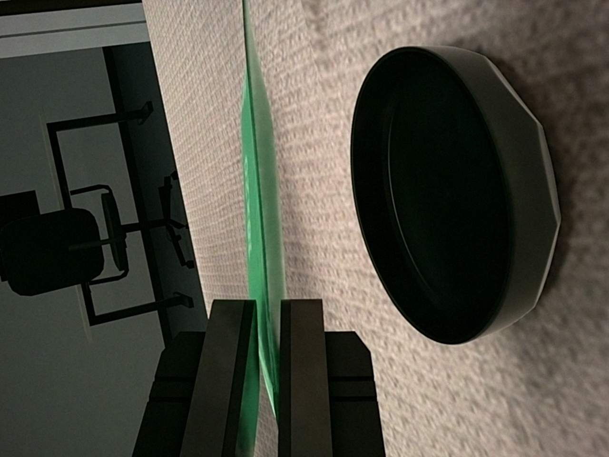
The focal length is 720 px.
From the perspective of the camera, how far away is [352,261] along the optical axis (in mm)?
300

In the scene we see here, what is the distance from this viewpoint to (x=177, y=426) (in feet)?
0.313

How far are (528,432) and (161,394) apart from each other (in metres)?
0.137

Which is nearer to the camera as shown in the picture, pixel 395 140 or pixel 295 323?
pixel 295 323

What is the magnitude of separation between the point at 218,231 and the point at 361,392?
0.432 m

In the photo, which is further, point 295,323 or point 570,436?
point 570,436

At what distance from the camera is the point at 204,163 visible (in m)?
0.524

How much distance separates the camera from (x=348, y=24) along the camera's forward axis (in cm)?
25.8

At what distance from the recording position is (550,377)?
189mm

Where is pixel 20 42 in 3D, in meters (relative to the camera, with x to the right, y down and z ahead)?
(-0.383, -0.252, 0.969)

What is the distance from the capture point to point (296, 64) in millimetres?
313

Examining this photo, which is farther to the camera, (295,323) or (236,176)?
(236,176)

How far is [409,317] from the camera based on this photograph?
0.708ft

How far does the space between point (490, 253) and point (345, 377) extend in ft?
0.318

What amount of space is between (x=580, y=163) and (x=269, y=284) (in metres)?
0.087

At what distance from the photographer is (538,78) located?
0.170 metres

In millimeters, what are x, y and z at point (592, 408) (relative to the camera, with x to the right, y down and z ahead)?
(71, 44, 176)
